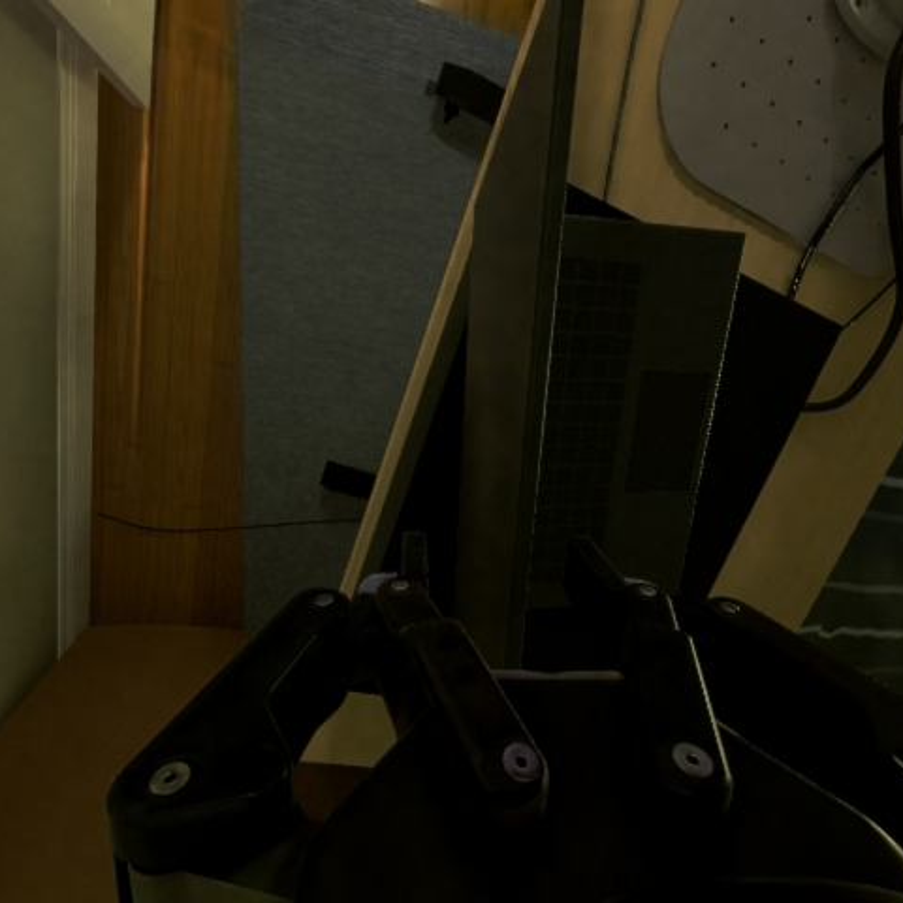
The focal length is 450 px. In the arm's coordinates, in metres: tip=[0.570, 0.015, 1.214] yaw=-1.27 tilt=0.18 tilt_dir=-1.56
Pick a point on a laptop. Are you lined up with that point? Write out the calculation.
Laptop: pixel (606, 426)
Where the gripper would land: (362, 352)
Gap right in the image ~ 0.169 m
Gap up in the image ~ 0.004 m
Image right, in the arm's axes = (cos(yaw), sin(yaw)) = (cos(-1.27), sin(-1.27)) = (0.296, -0.955)
Image up, in the arm's axes = (-sin(yaw), cos(yaw)) = (0.955, 0.296)
Move = gap right * image right + gap up * image up = 0.169 * (0.296, -0.955) + 0.004 * (0.955, 0.296) = (0.054, -0.160) m
New position = tip + move = (0.570, 0.015) + (0.054, -0.160) = (0.624, -0.145) m
Length of the move = sqrt(0.054**2 + (-0.160)**2) = 0.169 m
Lined up (within 0.02 m)? 0.169 >= 0.02, so no
